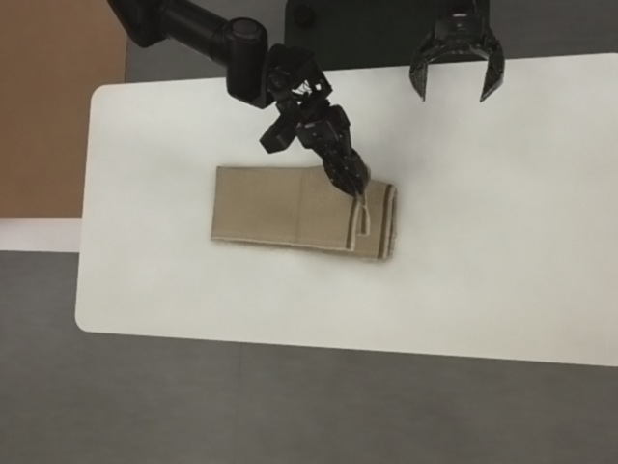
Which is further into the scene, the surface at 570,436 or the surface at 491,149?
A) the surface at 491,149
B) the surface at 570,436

B

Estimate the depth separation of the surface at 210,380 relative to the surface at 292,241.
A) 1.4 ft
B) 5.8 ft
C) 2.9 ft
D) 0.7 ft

C

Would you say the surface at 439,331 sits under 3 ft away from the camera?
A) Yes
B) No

B

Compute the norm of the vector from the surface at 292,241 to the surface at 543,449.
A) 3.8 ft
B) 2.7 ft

A

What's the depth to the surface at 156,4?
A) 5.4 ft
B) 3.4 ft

B

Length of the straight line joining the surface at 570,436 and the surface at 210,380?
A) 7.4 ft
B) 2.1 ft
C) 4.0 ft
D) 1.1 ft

C

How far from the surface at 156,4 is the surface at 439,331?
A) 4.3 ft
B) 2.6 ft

B

